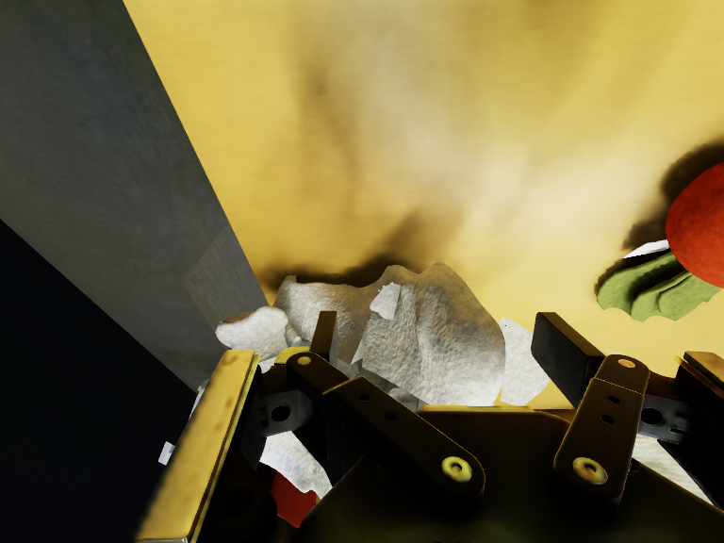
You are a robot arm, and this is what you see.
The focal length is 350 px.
The camera is separated from the point at column 409, row 25 by 0.144 meters.
As for the point at column 666, row 404 and the point at column 721, row 525, the farther away is the point at column 666, row 404.
Along the camera's viewing axis, the point at column 474, row 277 is 0.261 meters out.
